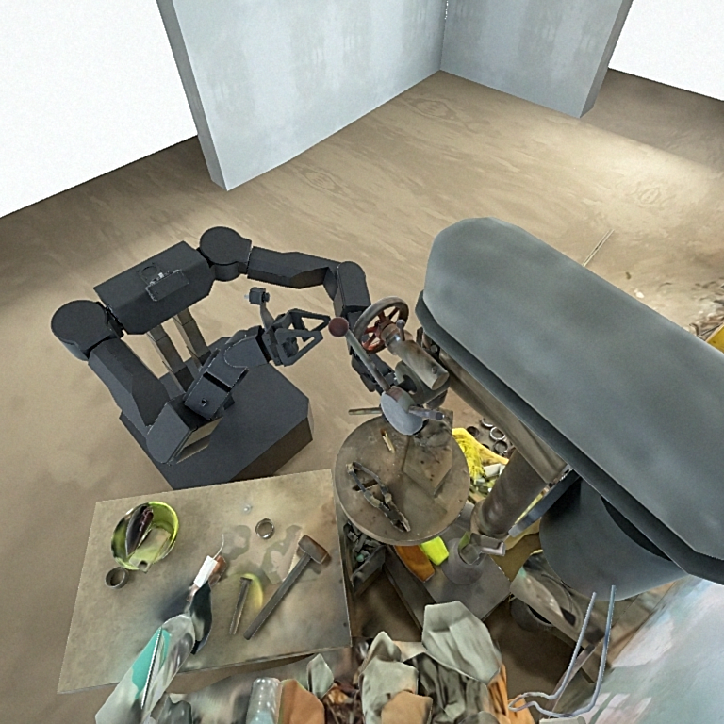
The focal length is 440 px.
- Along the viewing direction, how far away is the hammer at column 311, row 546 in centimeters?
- Roughly 129.7 cm.
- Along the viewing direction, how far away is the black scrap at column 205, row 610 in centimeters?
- Roughly 116.7 cm.
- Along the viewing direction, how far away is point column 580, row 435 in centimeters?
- Roughly 57.1 cm.
